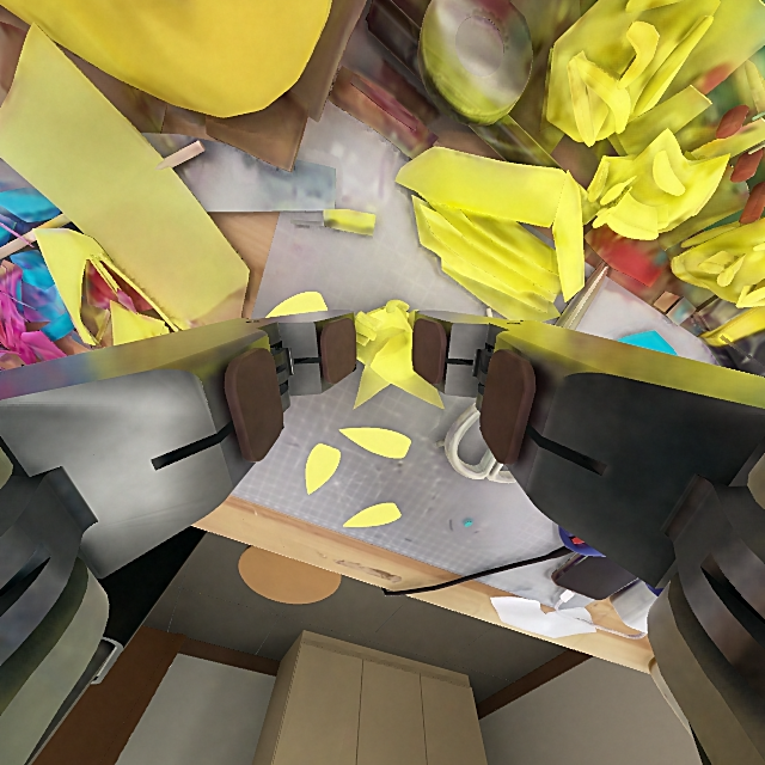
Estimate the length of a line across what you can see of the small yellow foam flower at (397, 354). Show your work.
Actual size ≈ 5.3 cm
Edges: (397, 300), (398, 387)
Apparent size = √((398 - 397)² + (387 - 300)²) = 87 px
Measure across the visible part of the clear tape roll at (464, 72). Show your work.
Actual size ≈ 5.3 cm
Edges: (418, 63), (531, 63)
Apparent size = 531 - 418 = 113 px
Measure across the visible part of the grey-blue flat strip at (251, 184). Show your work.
Actual size ≈ 8.8 cm
Edges: (172, 167), (335, 203)
Apparent size = √((335 - 172)² + (203 - 167)²) = 167 px
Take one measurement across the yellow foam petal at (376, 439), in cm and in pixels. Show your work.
Actual size ≈ 5.5 cm
Edges: (344, 429), (407, 449)
Apparent size = √((407 - 344)² + (449 - 429)²) = 66 px
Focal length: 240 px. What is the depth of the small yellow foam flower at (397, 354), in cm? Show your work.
Depth = focal length × actual size / apparent size = 240 × 5.3 / 87 = 14.6 cm
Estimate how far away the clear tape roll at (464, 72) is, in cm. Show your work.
Depth = focal length × actual size / apparent size = 240 × 5.3 / 113 = 11.3 cm
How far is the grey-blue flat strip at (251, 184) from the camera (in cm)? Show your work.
Depth = focal length × actual size / apparent size = 240 × 8.8 / 167 = 12.6 cm
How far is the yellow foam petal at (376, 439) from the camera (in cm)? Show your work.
Depth = focal length × actual size / apparent size = 240 × 5.5 / 66 = 20.0 cm
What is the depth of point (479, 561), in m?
0.26
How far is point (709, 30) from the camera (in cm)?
8.1
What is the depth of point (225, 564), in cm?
147.4
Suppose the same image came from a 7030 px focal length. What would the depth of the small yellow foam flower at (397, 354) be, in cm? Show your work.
Depth = focal length × actual size / apparent size = 7030 × 5.3 / 87 = 428.3 cm
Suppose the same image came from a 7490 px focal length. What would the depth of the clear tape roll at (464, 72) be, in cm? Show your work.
Depth = focal length × actual size / apparent size = 7490 × 5.3 / 113 = 351.3 cm
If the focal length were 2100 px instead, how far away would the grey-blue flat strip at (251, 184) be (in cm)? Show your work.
Depth = focal length × actual size / apparent size = 2100 × 8.8 / 167 = 110.7 cm
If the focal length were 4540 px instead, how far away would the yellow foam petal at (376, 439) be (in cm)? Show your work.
Depth = focal length × actual size / apparent size = 4540 × 5.5 / 66 = 378.3 cm
